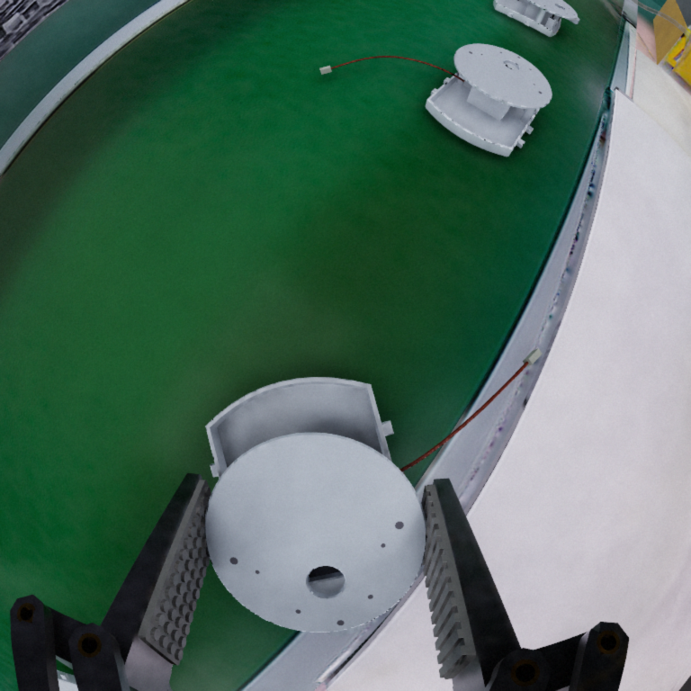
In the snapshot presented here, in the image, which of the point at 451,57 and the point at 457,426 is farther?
the point at 451,57

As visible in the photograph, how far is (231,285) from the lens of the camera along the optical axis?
0.165 meters

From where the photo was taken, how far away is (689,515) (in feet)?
0.452

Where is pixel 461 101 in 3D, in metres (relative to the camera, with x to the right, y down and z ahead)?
(0.075, -0.158, 0.183)

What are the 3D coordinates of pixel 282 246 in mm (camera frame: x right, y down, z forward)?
(-31, -48, 168)

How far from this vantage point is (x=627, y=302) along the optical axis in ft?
0.516

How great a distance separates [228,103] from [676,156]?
36.6 cm

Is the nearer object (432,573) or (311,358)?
(432,573)

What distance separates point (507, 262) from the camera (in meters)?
0.168

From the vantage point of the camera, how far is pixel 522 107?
0.500ft

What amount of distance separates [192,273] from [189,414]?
7.0cm

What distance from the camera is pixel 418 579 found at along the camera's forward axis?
13.8cm

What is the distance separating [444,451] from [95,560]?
7.96 inches

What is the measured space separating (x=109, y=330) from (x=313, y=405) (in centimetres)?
12.5

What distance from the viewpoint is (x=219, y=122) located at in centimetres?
18.2

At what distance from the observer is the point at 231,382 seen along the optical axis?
15.8 centimetres

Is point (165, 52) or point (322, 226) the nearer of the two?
point (322, 226)
